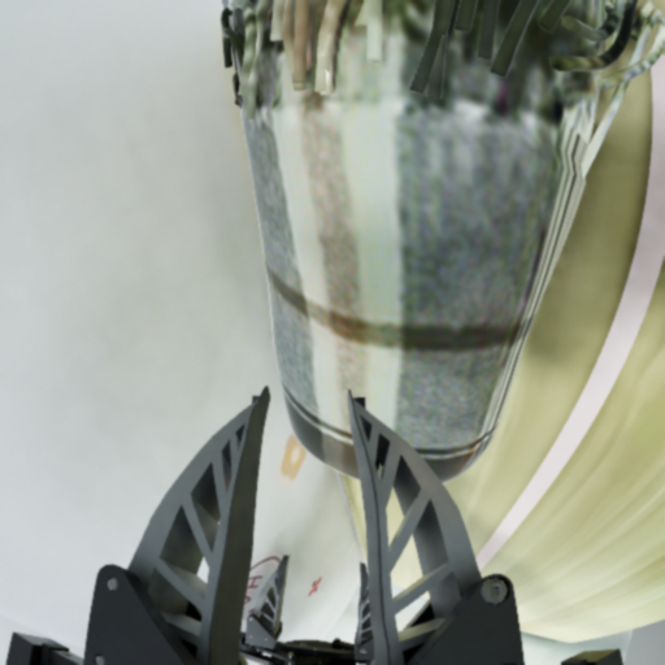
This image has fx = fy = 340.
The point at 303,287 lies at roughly 0.124 metres from the camera.
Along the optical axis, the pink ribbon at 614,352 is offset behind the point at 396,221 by 0.047 metres.
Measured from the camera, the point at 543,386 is 0.170 metres away.
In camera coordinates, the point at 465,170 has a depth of 0.068 metres.
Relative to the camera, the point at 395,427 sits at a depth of 0.146 metres.
